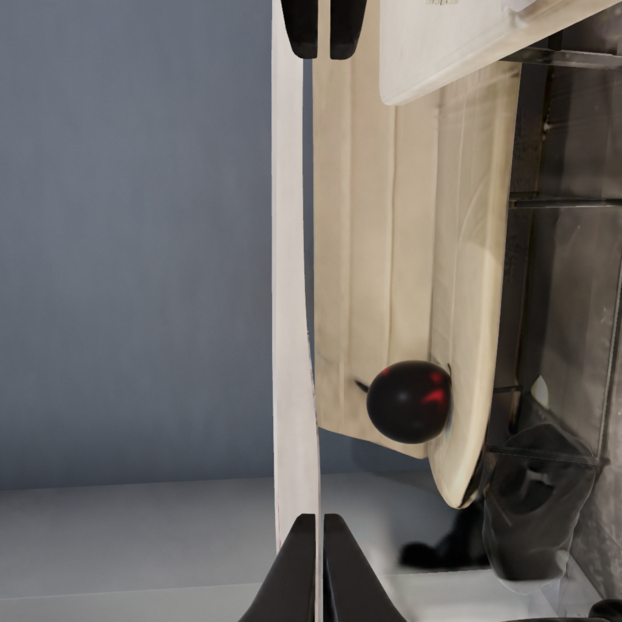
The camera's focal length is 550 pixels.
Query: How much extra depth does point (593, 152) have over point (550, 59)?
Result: Point (593, 152) sits 62 centimetres further back.
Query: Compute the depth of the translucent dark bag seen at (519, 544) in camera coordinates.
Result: I'd say 168 centimetres.
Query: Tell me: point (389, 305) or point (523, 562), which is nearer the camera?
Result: Point (523, 562).
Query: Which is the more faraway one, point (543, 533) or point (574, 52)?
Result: Point (543, 533) is the farther one.
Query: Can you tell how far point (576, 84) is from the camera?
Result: About 171 centimetres.
